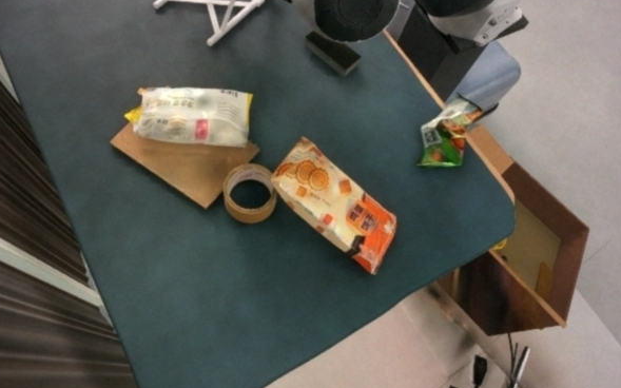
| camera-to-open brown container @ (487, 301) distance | 135.6 centimeters |
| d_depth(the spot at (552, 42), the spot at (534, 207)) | 70.0 centimeters |
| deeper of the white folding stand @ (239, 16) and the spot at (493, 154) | the spot at (493, 154) |
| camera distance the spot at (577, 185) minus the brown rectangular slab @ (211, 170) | 100.4 centimeters |
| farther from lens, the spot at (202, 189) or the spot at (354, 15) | the spot at (202, 189) |
